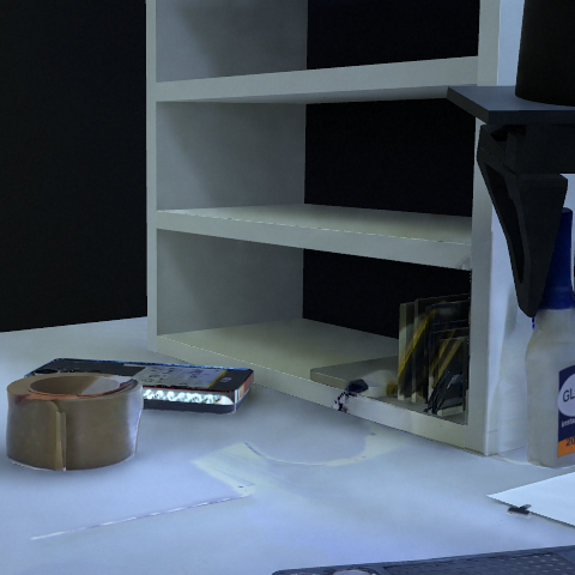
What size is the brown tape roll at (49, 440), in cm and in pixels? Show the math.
True size ≈ 8.3 cm
Edge pixels: (5, 421), (139, 421)
Size in the image = 139 - 5 = 134 px
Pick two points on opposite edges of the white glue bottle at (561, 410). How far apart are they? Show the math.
True size ≈ 7.4 cm
Edge pixels: (560, 310), (562, 469)
Size in the image = √((562 - 560)² + (469 - 310)²) = 159 px
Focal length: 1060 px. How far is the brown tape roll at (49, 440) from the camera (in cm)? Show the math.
Distance = focal length × true size / size in the image = 1060 × 8.3 / 134 = 65.7 cm
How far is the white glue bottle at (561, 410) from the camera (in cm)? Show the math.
Distance = focal length × true size / size in the image = 1060 × 7.4 / 159 = 49.3 cm
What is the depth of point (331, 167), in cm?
102.4
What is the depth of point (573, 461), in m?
0.497
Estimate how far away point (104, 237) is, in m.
1.414
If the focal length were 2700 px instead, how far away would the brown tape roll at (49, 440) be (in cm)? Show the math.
Distance = focal length × true size / size in the image = 2700 × 8.3 / 134 = 167.2 cm
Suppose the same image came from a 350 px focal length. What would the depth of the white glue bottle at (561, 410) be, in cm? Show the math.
Distance = focal length × true size / size in the image = 350 × 7.4 / 159 = 16.3 cm
